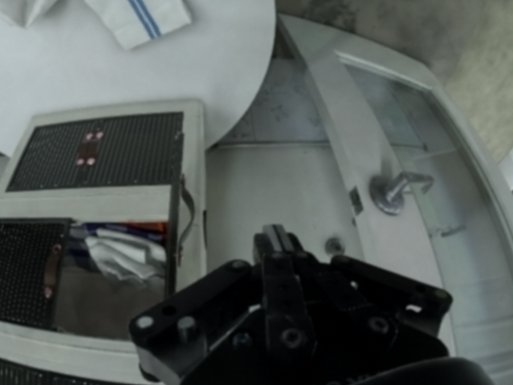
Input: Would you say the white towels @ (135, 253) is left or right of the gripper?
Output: Left.
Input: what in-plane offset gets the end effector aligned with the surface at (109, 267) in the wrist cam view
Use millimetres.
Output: Left by 231 mm / down by 193 mm.
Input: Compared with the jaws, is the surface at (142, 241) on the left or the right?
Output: Left.
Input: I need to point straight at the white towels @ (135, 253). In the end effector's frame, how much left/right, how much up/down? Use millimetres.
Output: Left by 169 mm / down by 152 mm.
